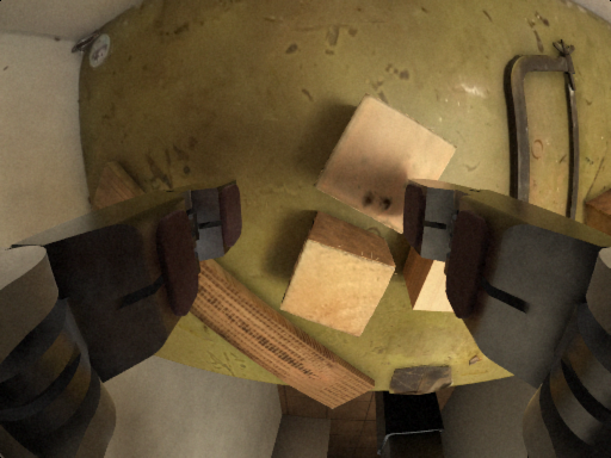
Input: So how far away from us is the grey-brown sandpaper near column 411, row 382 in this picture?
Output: 33.9 cm
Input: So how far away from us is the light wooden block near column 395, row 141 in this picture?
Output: 16.4 cm
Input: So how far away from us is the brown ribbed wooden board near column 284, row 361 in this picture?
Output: 33.4 cm
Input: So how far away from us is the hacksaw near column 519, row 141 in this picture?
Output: 19.8 cm
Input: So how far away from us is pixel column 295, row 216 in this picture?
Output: 27.7 cm
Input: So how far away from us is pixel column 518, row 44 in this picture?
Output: 16.9 cm
